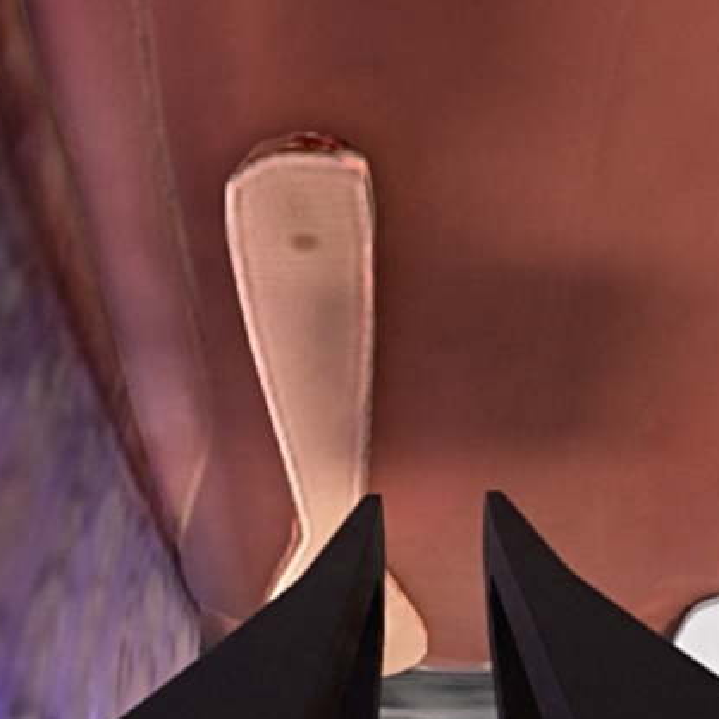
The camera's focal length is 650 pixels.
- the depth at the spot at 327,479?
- Roughly 20.6 centimetres
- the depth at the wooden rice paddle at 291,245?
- Roughly 14.2 centimetres
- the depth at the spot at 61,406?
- Roughly 14.5 centimetres
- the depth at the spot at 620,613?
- Roughly 6.3 centimetres
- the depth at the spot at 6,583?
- Roughly 11.4 centimetres
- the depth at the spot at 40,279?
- Roughly 13.2 centimetres
